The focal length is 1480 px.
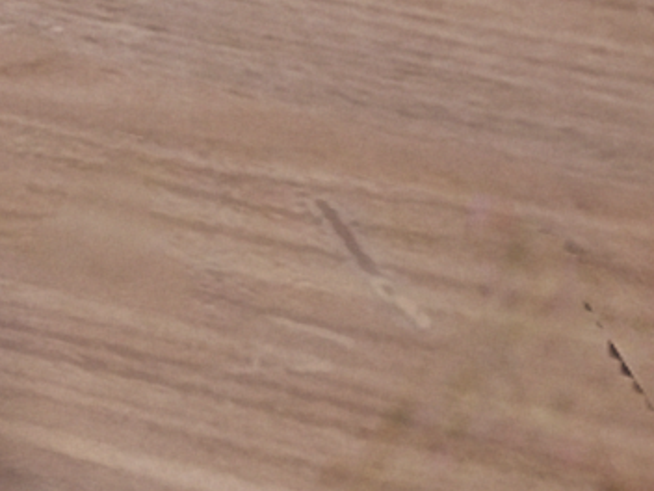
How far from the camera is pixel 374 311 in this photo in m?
0.33

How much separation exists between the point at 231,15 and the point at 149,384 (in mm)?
94

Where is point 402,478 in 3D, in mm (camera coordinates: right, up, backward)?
(16, -49, -316)

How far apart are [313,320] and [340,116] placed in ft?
0.17

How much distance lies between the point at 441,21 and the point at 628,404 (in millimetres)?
101

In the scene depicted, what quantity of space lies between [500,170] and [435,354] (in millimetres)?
48

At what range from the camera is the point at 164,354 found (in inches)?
12.68

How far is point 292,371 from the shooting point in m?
0.32

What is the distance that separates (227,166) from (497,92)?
6.7cm

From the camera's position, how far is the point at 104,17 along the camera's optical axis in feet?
1.16

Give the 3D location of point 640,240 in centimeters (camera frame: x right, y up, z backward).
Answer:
(7.0, 0.1, -34.1)

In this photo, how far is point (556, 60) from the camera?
35.8cm

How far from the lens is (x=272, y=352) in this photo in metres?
0.32

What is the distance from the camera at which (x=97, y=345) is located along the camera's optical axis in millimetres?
322

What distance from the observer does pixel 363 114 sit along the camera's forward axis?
34.8 cm

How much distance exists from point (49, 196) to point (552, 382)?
4.69 inches

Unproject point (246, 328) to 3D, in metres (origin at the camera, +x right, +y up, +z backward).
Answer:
(-0.018, -0.018, -0.326)

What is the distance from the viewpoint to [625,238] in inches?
13.42
